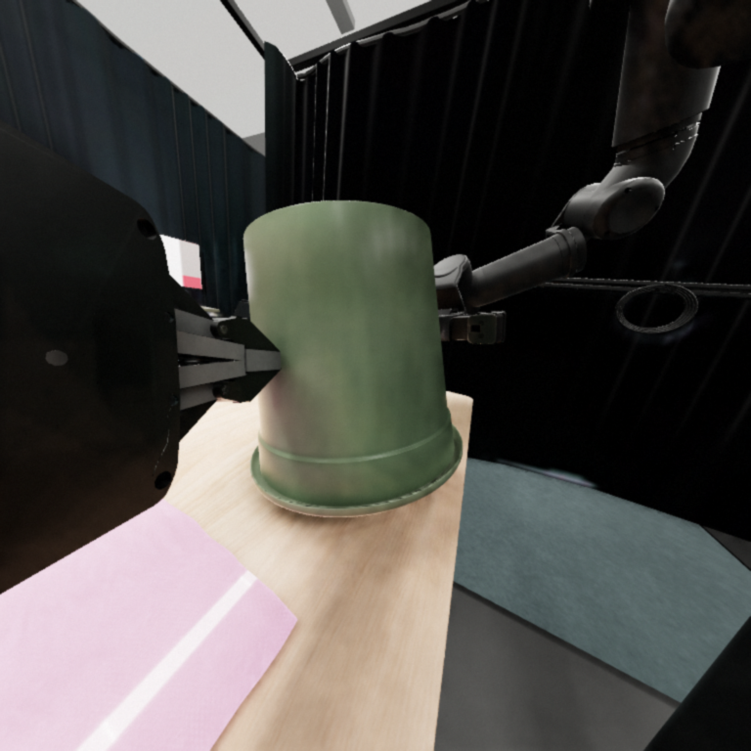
Which way is the spot at pixel (220, 406) from the gripper, left or right?
=> Left
How far must the end effector travel sideways and vertically to aim directly at the spot at pixel (445, 450)?
=> Right by 13.5 cm; down by 7.5 cm
Along the approach vector, what's the offset from the TCP to the spot at pixel (220, 406)?
=> 18.3 cm
